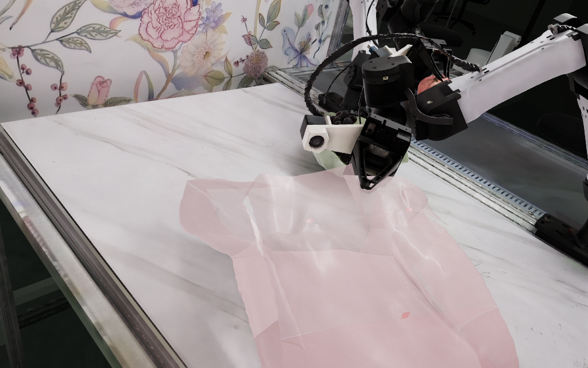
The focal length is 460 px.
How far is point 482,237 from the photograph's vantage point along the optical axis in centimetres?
85.9

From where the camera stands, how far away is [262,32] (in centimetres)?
126.7

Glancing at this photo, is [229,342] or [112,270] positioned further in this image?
[112,270]

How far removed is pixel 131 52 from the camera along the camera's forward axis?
1027mm

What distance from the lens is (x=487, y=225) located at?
0.90 m

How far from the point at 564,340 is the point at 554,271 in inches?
6.81

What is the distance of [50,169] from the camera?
747 millimetres

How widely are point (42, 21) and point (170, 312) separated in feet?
2.11

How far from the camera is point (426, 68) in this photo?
917 mm

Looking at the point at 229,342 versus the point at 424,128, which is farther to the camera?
the point at 424,128

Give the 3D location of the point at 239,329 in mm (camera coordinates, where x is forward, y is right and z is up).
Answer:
(568, -68, -179)

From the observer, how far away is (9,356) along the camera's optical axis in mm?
1169

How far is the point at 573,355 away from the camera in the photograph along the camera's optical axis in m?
0.66

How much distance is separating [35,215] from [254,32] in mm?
779

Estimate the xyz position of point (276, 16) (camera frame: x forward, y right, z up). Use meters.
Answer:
(1.274, -0.049, 0.464)

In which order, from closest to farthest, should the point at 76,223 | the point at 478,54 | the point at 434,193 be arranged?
the point at 76,223 → the point at 434,193 → the point at 478,54

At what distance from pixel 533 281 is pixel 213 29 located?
0.90 meters
